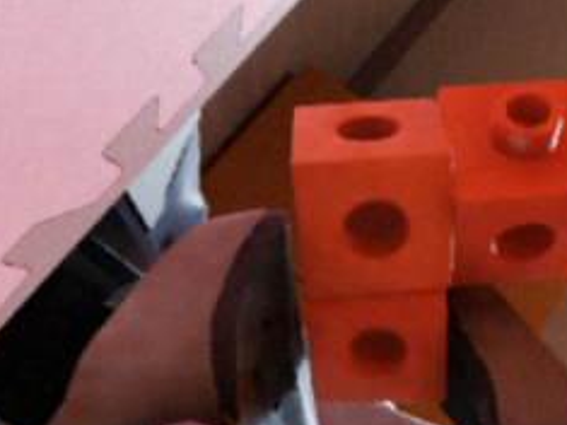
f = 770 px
how far apart the spot at (x=367, y=119) and the spot at (x=66, y=278)
Give it in cm.
=> approx. 60.6 centimetres
checking depth order, the spot at (x=66, y=278) or the orange linked cubes at (x=375, y=179) nearer the camera?
=> the orange linked cubes at (x=375, y=179)
Which is nearer to us in this shot, the spot at (x=104, y=271) or the spot at (x=1, y=54)?
=> the spot at (x=1, y=54)
